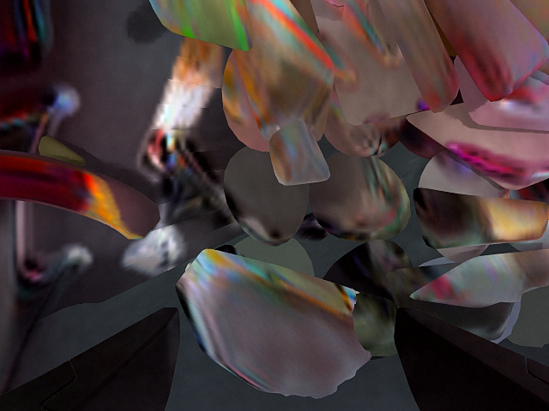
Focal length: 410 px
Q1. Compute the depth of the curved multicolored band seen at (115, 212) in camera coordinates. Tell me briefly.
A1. In camera coordinates, the curved multicolored band seen at (115, 212) has a depth of 0.089 m.

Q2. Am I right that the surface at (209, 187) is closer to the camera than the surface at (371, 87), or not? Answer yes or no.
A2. no

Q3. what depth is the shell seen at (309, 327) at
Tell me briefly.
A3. The camera is separated from the shell seen at (309, 327) by 0.108 m.

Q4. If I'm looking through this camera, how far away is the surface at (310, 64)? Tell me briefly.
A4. From where the picture was taken, the surface at (310, 64) is about 0.097 m away.

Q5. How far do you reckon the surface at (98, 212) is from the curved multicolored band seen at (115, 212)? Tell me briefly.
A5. Straight-line distance, the surface at (98, 212) to the curved multicolored band seen at (115, 212): 0.003 m.

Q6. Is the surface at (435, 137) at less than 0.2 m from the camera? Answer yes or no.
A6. yes

